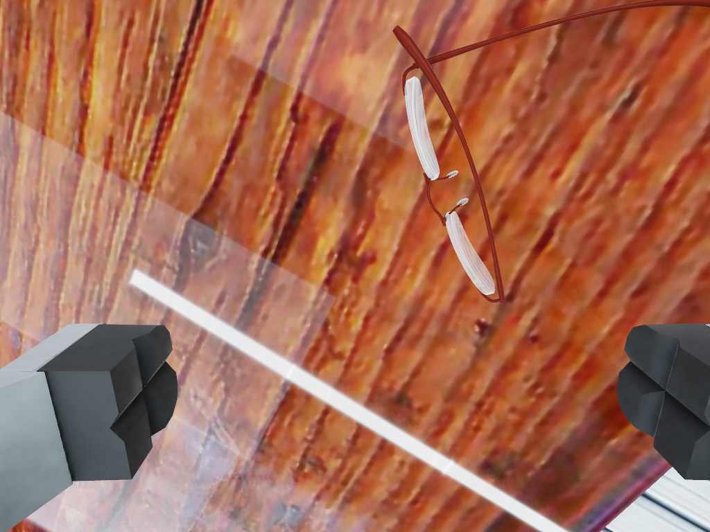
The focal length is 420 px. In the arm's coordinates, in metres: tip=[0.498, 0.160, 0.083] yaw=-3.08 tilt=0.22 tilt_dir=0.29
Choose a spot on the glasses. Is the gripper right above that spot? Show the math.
Glasses: at (484, 279)
Spot straight below the gripper: (435, 189)
Offset right in the image ≈ 0.029 m
Offset up in the image ≈ -0.045 m
Image right, in the arm's axes = (cos(yaw), sin(yaw)) = (cos(-3.08), sin(-3.08)) = (-0.998, -0.062)
Image up, in the arm's axes = (-sin(yaw), cos(yaw)) = (0.062, -0.998)
Move = offset right * image right + offset up * image up = 0.029 * (-0.998, -0.062) + (-0.045) * (0.062, -0.998) = (-0.032, 0.043) m
Target = tip + move = (0.498, 0.160) + (-0.032, 0.043) = (0.466, 0.203) m
Distance to move = sqrt((-0.032)^2 + 0.043^2) = 0.054 m
Lined up (within 0.02 m)? 0.054 >= 0.02, so no
